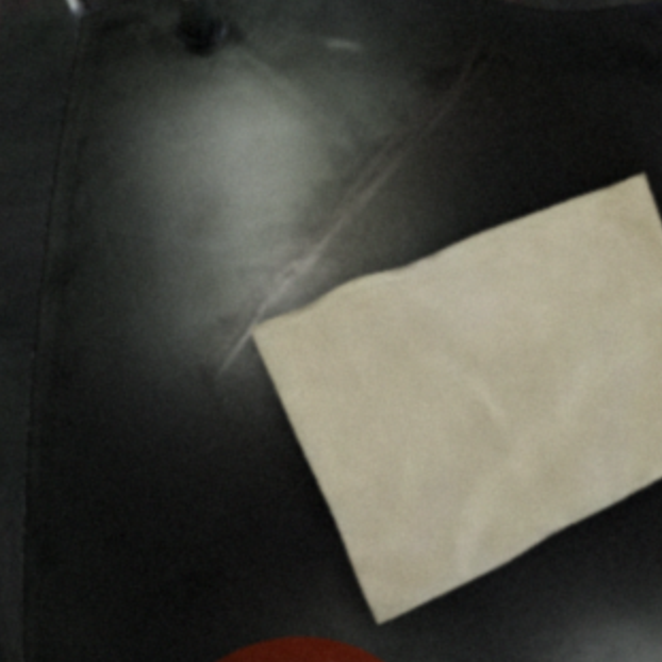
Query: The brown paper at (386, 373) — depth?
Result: 21.1cm
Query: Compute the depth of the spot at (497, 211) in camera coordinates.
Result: 22.9cm
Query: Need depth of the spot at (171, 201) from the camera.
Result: 21.6cm
